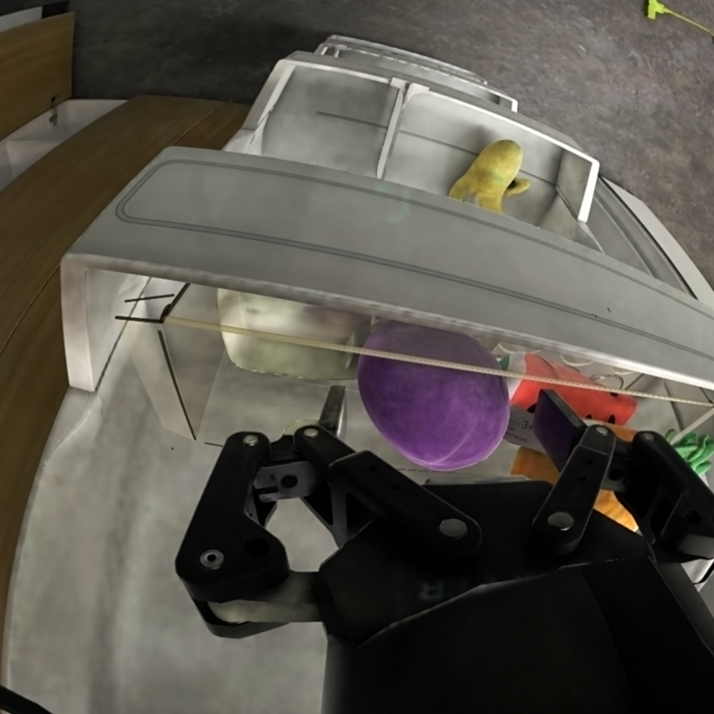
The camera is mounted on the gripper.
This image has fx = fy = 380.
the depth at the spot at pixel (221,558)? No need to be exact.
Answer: 7 centimetres
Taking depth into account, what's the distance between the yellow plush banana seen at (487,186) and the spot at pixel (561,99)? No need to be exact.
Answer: 108 centimetres
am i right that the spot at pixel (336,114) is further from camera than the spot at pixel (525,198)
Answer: No
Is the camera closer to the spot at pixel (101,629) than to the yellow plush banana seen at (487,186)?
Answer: Yes
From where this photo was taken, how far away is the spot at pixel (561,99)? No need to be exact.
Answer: 100 centimetres
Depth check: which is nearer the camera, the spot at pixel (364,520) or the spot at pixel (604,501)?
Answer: The spot at pixel (364,520)
